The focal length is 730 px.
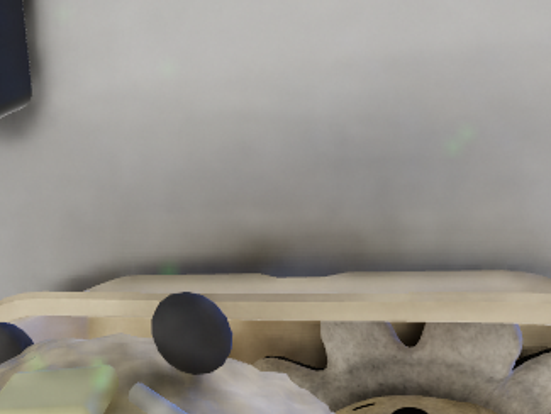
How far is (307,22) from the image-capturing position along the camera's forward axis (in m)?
0.186

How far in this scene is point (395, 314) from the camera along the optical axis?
15.4 cm

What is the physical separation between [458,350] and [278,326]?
55 mm

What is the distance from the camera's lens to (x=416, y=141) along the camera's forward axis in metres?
0.191

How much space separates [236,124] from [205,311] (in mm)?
129

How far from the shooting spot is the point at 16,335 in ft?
0.305

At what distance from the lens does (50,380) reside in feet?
0.238

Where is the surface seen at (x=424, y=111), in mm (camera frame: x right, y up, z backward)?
(36, 23, -188)

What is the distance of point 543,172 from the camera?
0.612ft

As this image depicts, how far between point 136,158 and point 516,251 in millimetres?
105

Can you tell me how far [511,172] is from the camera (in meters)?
0.188

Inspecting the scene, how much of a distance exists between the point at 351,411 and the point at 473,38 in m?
0.092

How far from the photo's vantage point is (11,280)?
23.9cm

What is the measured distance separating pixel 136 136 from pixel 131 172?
0.011 meters

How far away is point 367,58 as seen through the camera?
0.611ft

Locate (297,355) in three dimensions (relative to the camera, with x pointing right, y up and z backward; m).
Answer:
(0.006, -0.044, -0.217)

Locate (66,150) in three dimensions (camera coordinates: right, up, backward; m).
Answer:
(-0.063, 0.017, -0.215)
